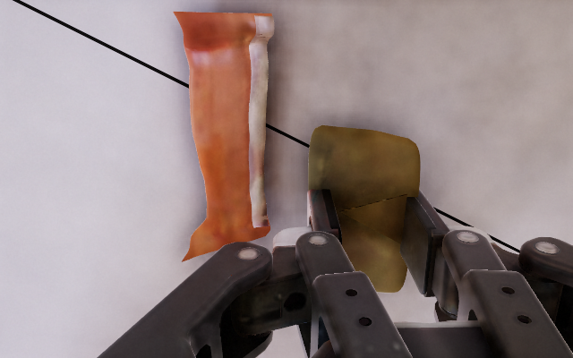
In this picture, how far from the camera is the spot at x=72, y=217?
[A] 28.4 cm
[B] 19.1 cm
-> B
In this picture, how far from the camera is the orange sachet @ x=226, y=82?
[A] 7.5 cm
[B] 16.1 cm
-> B
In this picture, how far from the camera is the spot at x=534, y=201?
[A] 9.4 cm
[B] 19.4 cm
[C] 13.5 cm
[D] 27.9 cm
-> B
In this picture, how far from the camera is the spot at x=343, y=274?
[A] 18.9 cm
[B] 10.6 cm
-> B
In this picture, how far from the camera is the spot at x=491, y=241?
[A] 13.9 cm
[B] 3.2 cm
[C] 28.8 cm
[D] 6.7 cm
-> A
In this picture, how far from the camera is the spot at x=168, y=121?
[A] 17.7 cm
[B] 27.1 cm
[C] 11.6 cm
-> A
